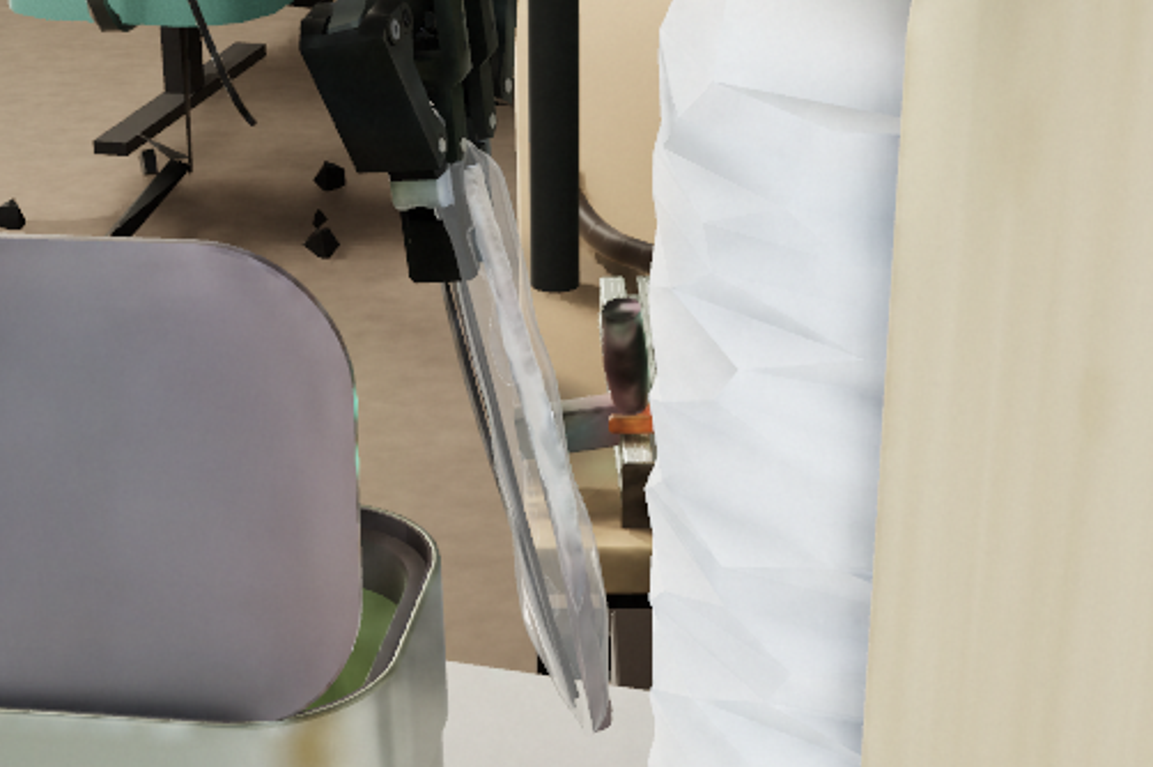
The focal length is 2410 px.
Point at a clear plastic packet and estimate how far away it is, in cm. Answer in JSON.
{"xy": [485, 288], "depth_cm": 74.6}
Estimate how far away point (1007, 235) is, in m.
0.28
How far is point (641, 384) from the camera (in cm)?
124.2
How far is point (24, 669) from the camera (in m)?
0.58
